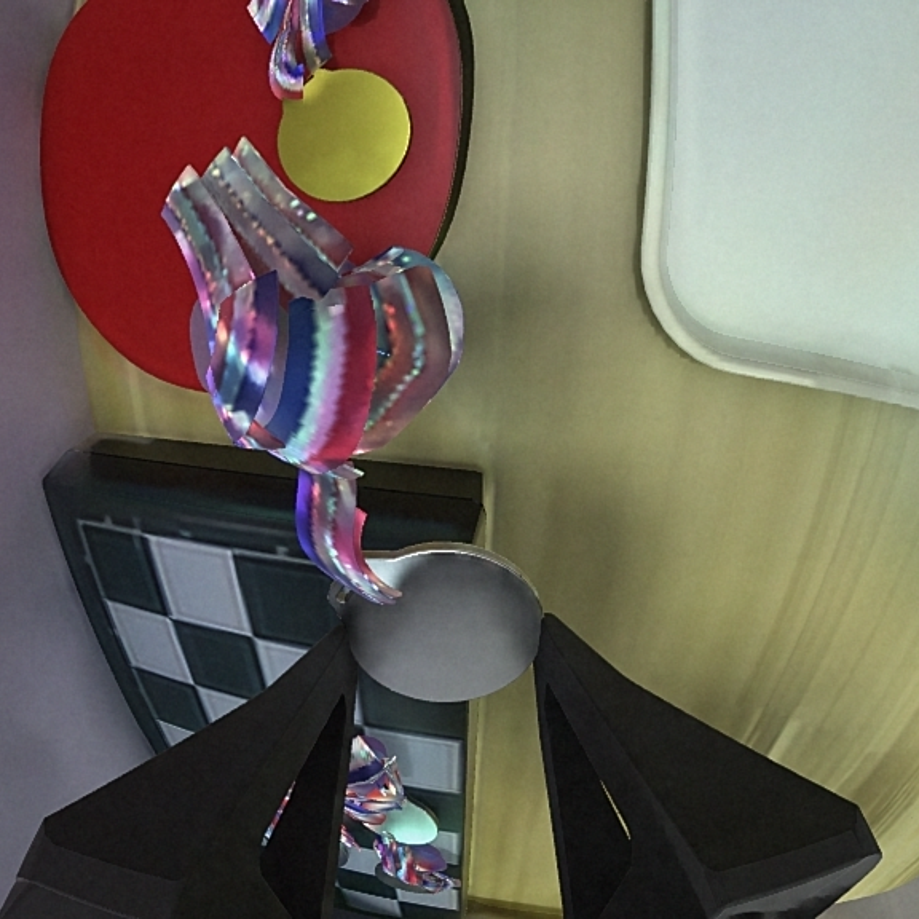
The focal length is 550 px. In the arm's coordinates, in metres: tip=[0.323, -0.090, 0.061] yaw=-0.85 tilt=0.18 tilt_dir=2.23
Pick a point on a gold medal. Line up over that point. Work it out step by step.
Gold medal: at (327, 142)
Spot straight below the gripper: (476, 526)
Error right in the picture ≈ -0.044 m
Error up in the picture ≈ 0.107 m
Picture right, in the arm's axes = (cos(yaw), sin(yaw)) = (cos(-0.85), sin(-0.85)) = (0.660, -0.751)
Picture up, in the arm's axes = (-sin(yaw), cos(yaw)) = (0.751, 0.660)
Move = error right × picture right + error up × picture up = -0.044 × (0.660, -0.751) + 0.107 × (0.751, 0.660) = (0.051, 0.104) m
Goal = tip + move = (0.323, -0.090) + (0.051, 0.104) = (0.374, 0.014) m
Length of the move = √(0.051² + 0.104²) = 0.116 m
Lined up before the move (within 0.02 m)? 0.116 ≥ 0.02, so no
